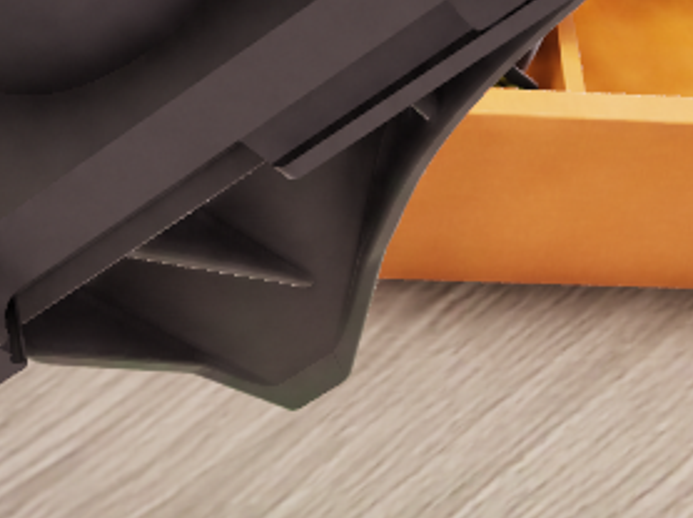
Prompt: I want to know how far pixel (567, 118) is from the camera.
Response: 0.395 meters.

Prompt: I want to know how far pixel (467, 120) is from the camera.
Response: 0.394 meters.

Prompt: Now find how far pixel (302, 232) is from pixel (619, 265).
Response: 0.157 meters.

Prompt: How far into the scene is pixel (597, 188), counting from the camera?
Response: 0.410 meters.

Prompt: Checking: how far is pixel (619, 265) from my camera right now?
Response: 0.430 meters.

